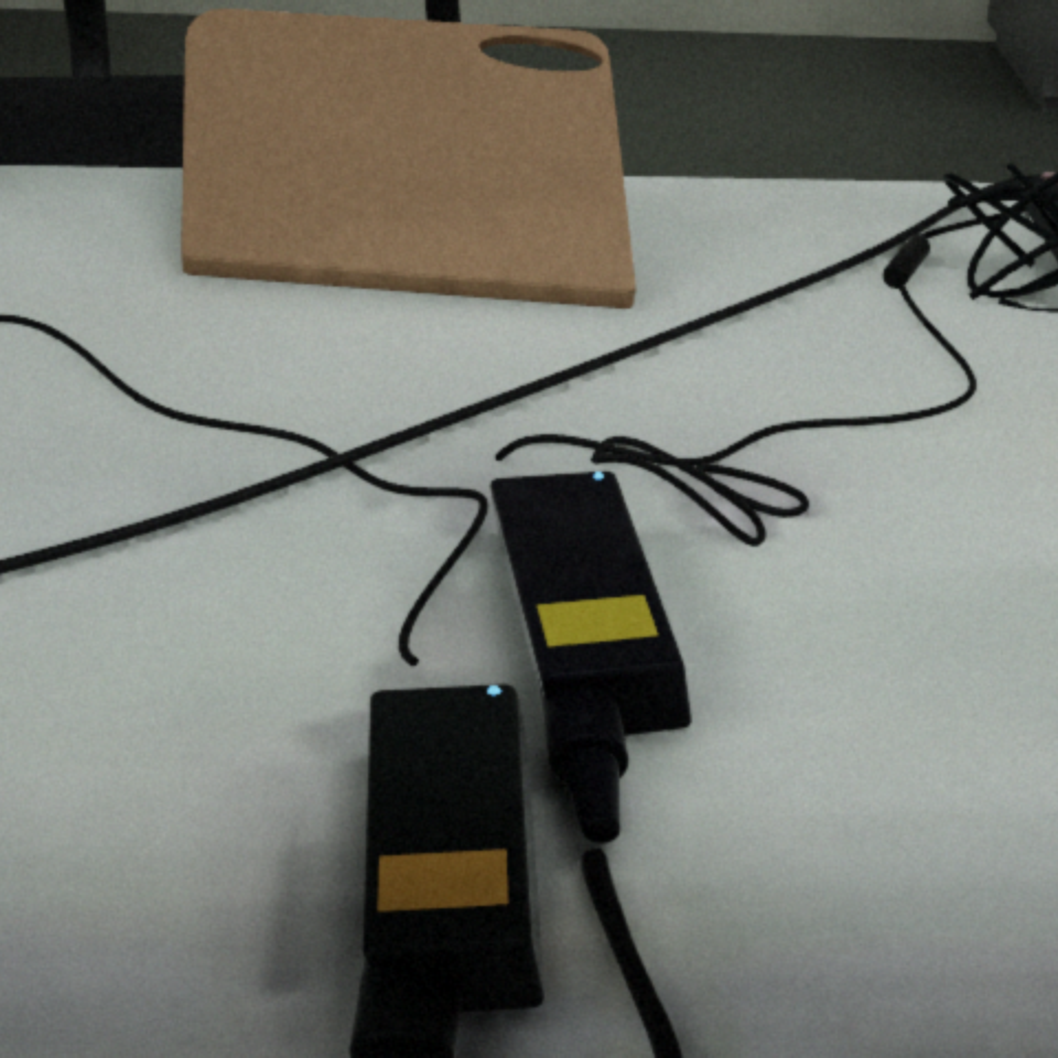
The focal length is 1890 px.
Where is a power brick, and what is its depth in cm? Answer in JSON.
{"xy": [457, 887], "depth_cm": 46.5}
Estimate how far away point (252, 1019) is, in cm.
46.2
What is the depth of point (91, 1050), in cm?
45.0
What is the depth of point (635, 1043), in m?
0.464
